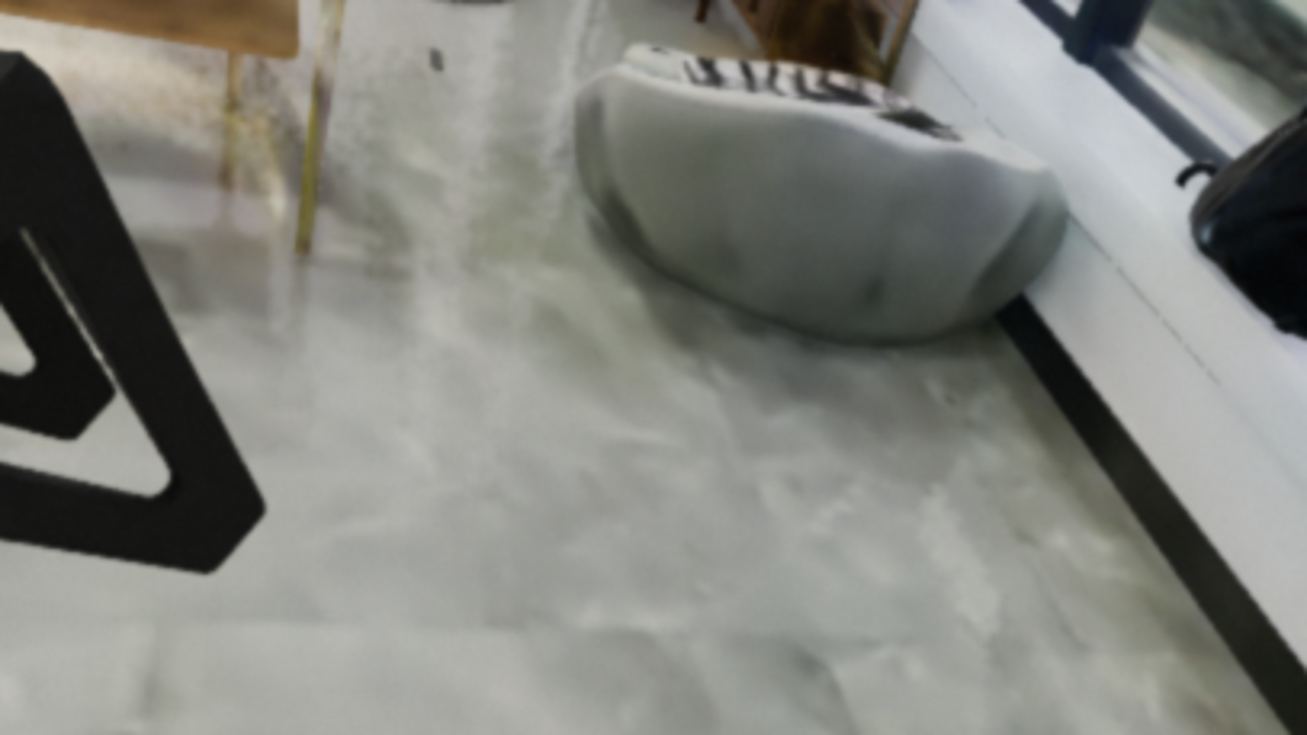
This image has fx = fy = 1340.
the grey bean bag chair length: 0.86m
